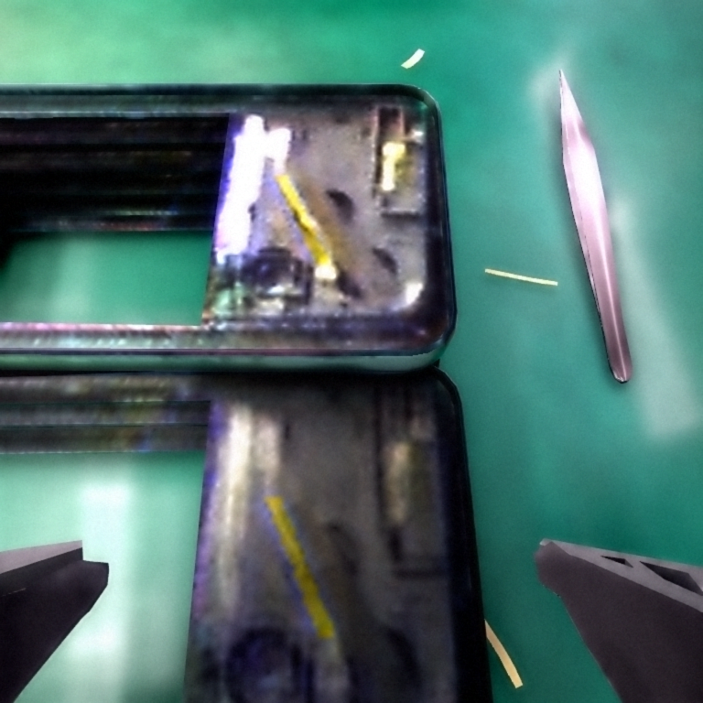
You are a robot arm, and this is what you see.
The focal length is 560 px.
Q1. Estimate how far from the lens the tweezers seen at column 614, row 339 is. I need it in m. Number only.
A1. 0.177

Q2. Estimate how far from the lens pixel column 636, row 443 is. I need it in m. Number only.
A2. 0.168

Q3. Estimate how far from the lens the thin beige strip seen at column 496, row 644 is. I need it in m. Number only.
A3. 0.144

